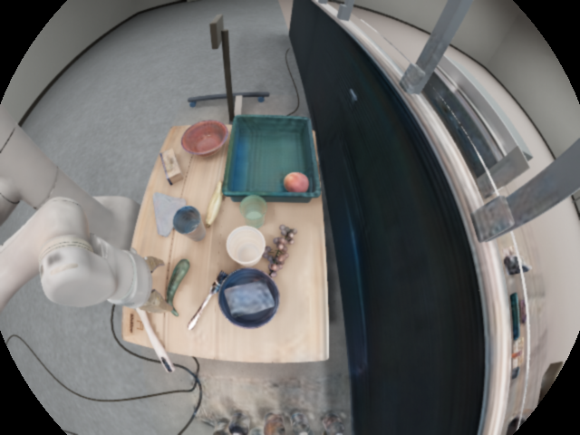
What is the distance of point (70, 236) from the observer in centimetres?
14.0

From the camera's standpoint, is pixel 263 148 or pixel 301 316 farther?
pixel 263 148

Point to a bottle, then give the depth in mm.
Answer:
(242, 419), 626 mm

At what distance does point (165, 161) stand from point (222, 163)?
0.199 metres

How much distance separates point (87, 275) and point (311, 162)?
23.99 inches

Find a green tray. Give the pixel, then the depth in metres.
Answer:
(252, 135), 0.739 metres

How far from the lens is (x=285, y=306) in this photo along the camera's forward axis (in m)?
0.524

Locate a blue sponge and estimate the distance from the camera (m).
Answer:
[236,294], 0.463 m

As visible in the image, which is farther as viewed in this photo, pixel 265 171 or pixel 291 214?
pixel 265 171

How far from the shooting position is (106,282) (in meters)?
0.172

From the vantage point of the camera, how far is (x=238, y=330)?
485 mm

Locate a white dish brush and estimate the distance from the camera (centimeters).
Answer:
[141,313], 43.3 centimeters

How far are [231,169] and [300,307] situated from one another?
0.435 metres

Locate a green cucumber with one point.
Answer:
[179,272]

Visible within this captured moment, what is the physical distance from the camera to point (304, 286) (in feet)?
1.807

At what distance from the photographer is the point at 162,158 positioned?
0.620 meters

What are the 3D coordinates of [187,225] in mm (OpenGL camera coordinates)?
(-286, -21, -551)

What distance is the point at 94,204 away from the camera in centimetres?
54.8

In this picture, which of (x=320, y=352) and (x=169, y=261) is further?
(x=169, y=261)

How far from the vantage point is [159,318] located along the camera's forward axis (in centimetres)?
46.3

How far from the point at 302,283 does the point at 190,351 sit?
35.7 centimetres

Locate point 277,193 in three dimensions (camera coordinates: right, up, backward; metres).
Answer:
(-0.033, 0.064, -0.567)
